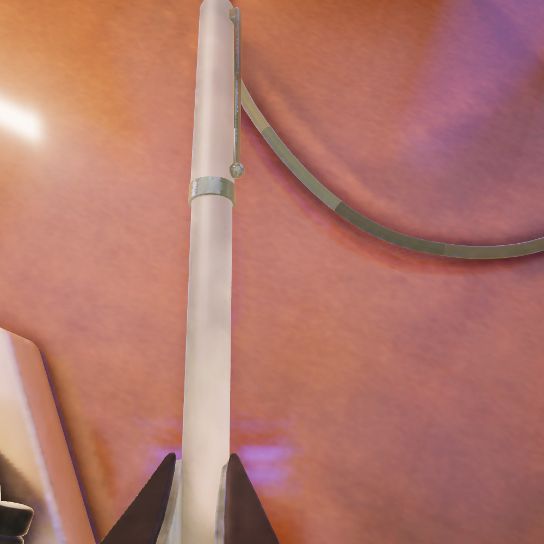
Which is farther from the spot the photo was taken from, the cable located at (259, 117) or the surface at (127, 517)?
cable located at (259, 117)
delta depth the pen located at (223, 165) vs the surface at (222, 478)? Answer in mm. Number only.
23
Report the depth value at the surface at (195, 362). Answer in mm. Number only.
105
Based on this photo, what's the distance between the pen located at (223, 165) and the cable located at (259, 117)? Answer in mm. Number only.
74
